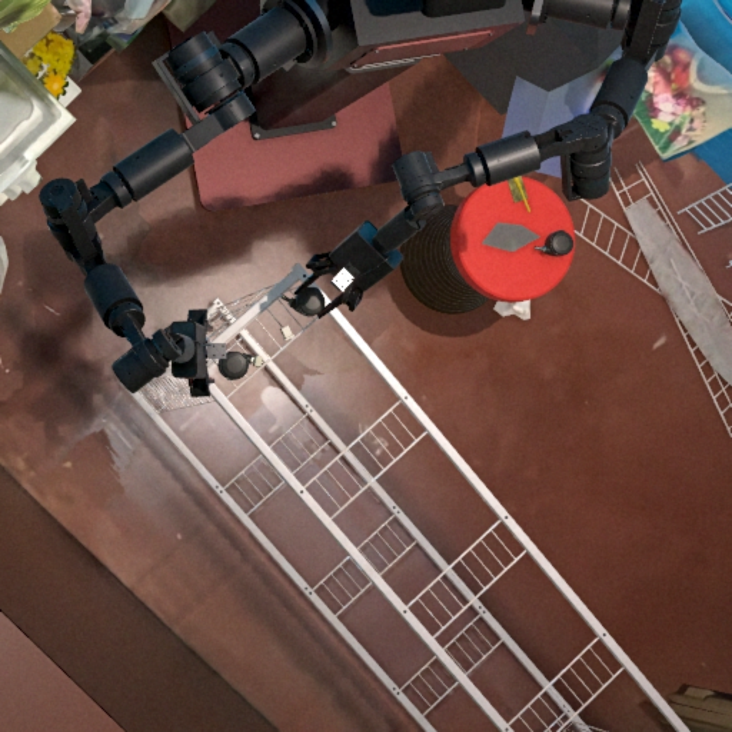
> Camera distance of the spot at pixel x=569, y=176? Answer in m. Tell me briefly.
The camera is 4.34 metres from the spot at pixel x=569, y=176.
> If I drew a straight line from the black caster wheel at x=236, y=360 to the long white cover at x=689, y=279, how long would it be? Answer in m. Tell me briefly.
Around 1.53 metres, point to point.
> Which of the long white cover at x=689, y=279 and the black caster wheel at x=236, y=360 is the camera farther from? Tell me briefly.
The long white cover lies farther out.
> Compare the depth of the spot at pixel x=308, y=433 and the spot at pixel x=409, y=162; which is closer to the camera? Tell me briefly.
The spot at pixel x=409, y=162 sits closer.
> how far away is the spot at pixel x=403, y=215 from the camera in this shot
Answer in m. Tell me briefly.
I'd estimate 4.25 metres.
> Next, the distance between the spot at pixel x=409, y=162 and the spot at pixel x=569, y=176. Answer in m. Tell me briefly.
It comes to 0.30 metres.
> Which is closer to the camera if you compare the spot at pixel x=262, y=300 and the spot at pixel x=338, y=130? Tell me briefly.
Looks like the spot at pixel x=262, y=300.
